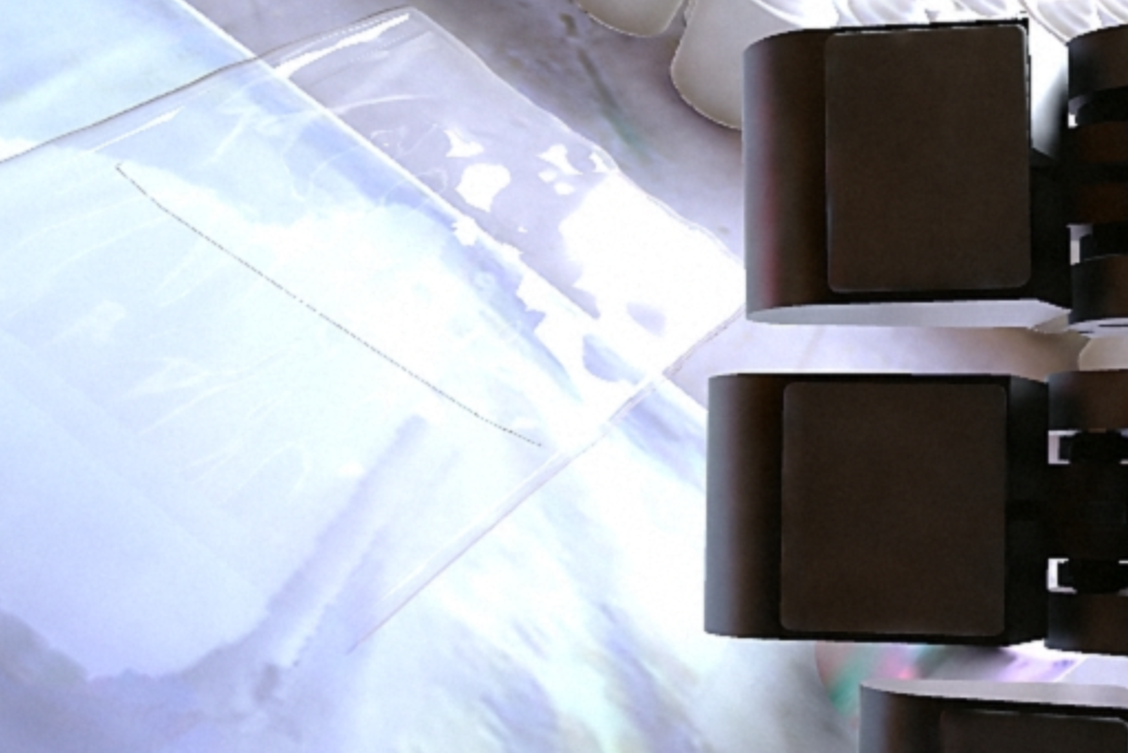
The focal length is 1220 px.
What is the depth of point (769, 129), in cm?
12.8
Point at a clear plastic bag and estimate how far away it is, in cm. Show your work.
Pixel: (283, 270)
Edge pixels: (123, 111), (558, 472)
Size in the image = √((558 − 123)² + (472 − 111)²) = 565 px
Real size ≈ 11.1 cm
Distance = focal length × real size / size in the image = 1220 × 11.1 / 565 = 24.0 cm
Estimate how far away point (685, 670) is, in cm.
22.1
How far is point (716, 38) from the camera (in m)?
0.343
